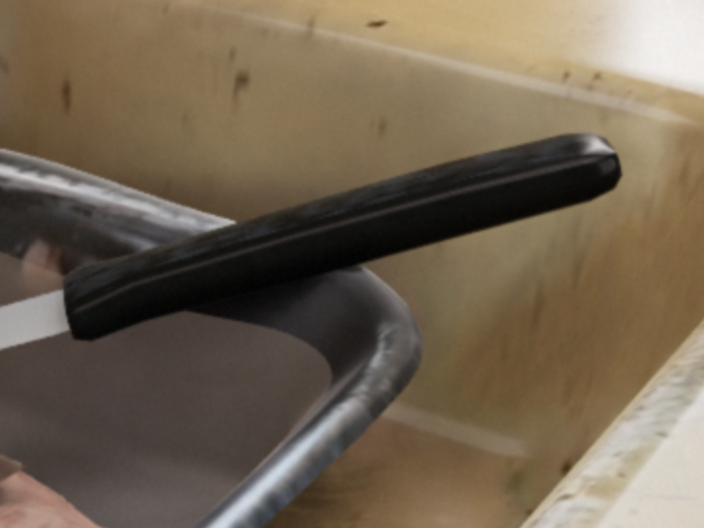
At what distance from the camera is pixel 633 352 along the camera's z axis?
1.886 ft

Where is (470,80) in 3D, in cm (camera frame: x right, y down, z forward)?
(3.3, -5.1, 59.8)

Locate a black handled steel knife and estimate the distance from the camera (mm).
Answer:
[360,234], 543 mm

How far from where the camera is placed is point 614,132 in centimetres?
57.8

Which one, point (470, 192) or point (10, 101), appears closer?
point (470, 192)

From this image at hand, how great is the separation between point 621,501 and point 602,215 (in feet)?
0.614

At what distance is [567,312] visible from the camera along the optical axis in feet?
1.931

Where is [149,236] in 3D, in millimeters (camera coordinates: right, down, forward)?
(-54, -7, 568)

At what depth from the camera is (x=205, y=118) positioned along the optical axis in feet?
2.096

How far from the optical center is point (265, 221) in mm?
552

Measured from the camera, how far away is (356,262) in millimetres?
547

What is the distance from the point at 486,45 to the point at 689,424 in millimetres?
201

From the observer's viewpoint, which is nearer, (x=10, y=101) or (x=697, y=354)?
(x=697, y=354)

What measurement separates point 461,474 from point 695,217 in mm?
97

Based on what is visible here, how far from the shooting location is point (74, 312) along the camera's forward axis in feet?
1.761

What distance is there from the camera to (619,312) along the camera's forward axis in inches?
22.81

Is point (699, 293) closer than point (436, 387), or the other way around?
point (699, 293)
